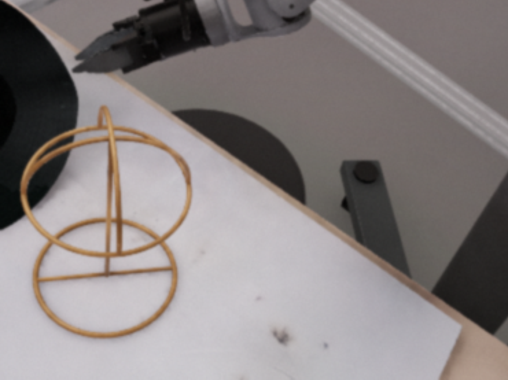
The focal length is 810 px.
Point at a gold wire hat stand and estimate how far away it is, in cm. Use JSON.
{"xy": [154, 143], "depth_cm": 77.9}
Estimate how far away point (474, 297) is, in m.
1.242
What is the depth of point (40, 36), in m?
0.948
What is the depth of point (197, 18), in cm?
96.4
